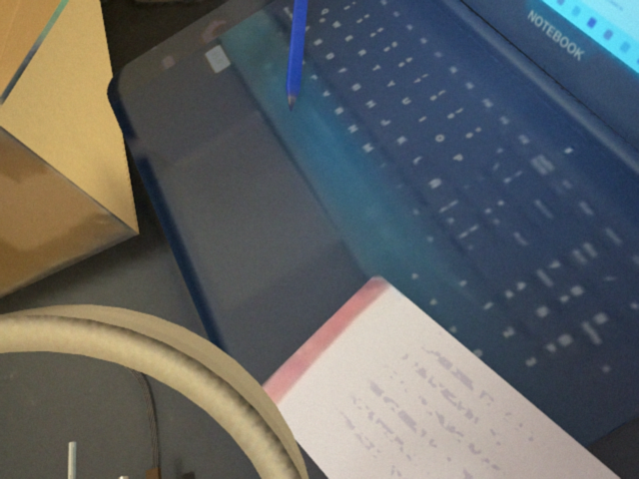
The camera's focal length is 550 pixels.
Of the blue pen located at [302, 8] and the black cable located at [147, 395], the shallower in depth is the black cable.
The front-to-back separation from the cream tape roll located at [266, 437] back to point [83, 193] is 26 cm.
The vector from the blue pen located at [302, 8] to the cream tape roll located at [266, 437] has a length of 36 cm.
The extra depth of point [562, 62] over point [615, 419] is 8 cm.
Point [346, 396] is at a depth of 26 cm.
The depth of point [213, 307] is 31 cm.
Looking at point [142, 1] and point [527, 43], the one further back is point [142, 1].
